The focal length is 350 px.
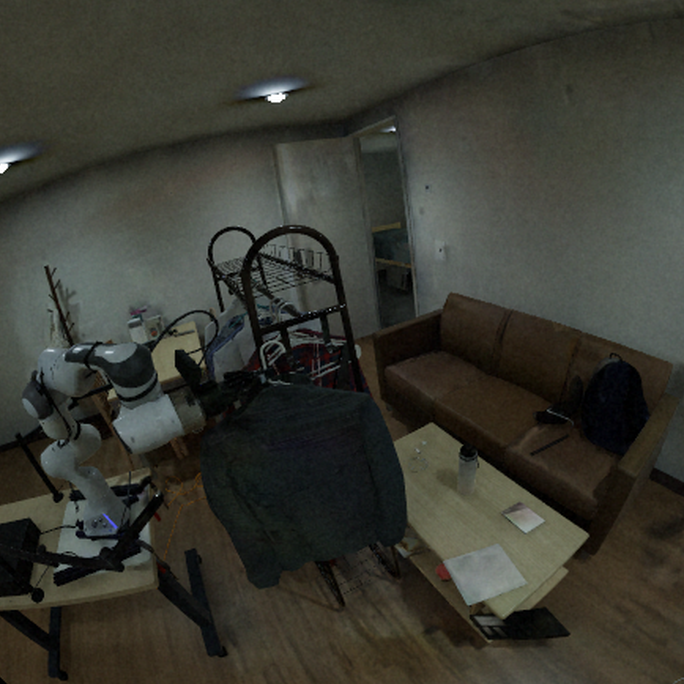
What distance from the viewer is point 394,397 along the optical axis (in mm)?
2561

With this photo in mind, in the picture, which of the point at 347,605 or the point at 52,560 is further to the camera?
the point at 347,605

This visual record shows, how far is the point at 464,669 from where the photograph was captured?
0.932 metres

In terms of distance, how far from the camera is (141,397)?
1.961 feet

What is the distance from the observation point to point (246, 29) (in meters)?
1.039

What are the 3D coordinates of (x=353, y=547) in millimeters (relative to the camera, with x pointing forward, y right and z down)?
(1008, 30, 676)

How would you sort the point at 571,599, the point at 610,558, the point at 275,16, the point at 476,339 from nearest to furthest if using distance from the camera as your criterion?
the point at 275,16 < the point at 571,599 < the point at 610,558 < the point at 476,339

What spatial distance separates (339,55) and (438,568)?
2680mm

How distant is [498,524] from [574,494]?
40.1 centimetres

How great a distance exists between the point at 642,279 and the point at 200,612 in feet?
8.831

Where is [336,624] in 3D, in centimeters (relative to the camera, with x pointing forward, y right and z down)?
(125.6, -4.8, 132.4)

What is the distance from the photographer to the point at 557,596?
3.612ft

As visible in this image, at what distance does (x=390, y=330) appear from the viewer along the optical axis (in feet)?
8.320

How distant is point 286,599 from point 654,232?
2.596 metres

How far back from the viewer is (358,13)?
1.034 m

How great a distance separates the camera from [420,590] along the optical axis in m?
1.361

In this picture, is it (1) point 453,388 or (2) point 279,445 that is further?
(1) point 453,388
